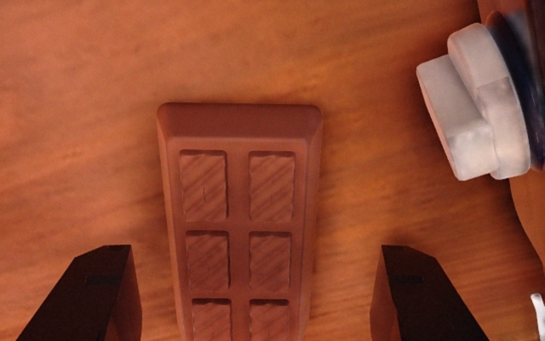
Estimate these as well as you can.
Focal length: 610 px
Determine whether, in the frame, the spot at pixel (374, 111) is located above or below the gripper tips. Above
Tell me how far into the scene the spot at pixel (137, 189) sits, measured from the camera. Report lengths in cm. Roughly 13.9 cm
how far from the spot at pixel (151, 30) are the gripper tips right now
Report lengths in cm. Roughly 5.7 cm
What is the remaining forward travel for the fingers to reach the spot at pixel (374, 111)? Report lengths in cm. Roughly 1.6 cm
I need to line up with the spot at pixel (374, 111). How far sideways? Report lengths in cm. 2.5 cm to the right
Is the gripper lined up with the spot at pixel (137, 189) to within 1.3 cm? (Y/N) N
